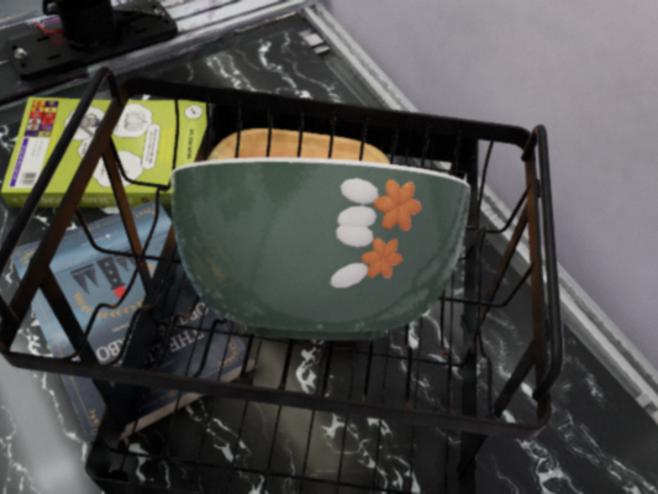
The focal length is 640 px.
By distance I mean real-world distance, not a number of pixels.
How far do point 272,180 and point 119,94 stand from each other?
0.20 metres

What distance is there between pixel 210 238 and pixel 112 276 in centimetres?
35.8

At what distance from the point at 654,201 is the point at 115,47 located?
63.8cm

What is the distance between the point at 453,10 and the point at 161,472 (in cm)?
53.9

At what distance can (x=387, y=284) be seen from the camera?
0.28m

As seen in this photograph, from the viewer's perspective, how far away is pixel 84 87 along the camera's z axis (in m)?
0.79

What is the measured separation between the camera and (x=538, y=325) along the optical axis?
33.1 cm

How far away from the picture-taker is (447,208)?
0.941ft

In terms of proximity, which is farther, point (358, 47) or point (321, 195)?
point (358, 47)

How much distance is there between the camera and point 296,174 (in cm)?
26.0

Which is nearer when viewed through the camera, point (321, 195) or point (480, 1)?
point (321, 195)

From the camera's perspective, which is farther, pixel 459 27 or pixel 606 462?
pixel 459 27

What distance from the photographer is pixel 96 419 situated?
0.52 meters

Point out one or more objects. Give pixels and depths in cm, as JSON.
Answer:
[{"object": "black wire dish rack", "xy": [387, 124], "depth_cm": 42.2}]

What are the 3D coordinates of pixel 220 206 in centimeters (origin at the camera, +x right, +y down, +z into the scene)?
(-4.6, -1.7, 27.3)

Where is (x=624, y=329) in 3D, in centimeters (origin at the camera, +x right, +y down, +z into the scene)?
(30.8, 8.6, 66.0)

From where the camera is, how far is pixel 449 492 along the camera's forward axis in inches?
20.49

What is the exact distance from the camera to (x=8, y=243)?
310 millimetres
